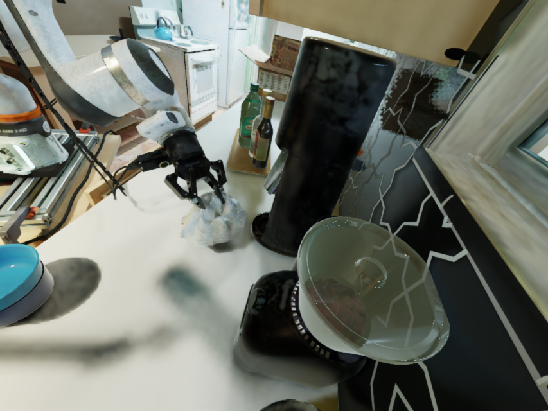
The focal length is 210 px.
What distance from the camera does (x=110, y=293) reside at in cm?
38.9

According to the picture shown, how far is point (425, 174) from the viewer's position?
296 mm

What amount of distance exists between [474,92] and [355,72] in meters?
0.153

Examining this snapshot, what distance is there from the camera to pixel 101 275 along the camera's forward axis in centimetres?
40.9

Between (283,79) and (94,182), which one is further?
(283,79)

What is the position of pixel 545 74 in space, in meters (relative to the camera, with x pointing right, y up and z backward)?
(0.311, 0.150, -0.241)

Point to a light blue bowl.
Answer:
(21, 268)

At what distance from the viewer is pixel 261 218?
0.586m

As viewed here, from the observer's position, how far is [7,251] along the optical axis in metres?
0.347

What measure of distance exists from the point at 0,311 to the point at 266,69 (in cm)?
152.1

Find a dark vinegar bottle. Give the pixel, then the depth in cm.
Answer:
[259, 160], 75.9 cm

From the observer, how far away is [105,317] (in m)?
0.361

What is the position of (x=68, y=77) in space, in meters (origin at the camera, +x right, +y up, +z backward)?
(-0.332, 0.206, -0.332)

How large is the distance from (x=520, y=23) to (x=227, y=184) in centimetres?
63.7

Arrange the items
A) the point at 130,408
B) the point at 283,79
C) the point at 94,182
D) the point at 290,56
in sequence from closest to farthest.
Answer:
1. the point at 130,408
2. the point at 94,182
3. the point at 283,79
4. the point at 290,56

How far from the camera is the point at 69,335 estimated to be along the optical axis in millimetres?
334

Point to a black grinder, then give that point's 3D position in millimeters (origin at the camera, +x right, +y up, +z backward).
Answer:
(401, 310), at (119, -99, -197)

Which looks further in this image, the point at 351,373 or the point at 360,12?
the point at 360,12

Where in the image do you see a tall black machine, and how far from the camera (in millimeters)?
(324, 106), 293 millimeters

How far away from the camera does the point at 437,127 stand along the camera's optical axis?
30.4 centimetres

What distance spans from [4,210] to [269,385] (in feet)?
2.577
